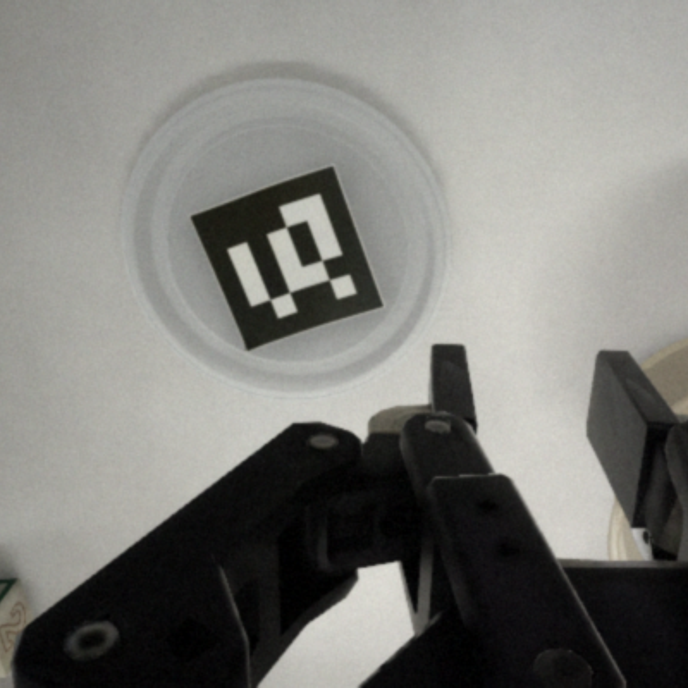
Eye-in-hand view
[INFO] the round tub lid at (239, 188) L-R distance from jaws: 86 mm left
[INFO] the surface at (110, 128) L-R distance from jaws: 131 mm left
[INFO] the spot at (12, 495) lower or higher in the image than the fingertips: lower
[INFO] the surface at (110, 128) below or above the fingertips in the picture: above
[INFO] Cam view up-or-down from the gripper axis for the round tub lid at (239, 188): up
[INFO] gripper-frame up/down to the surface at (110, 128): 43 mm up
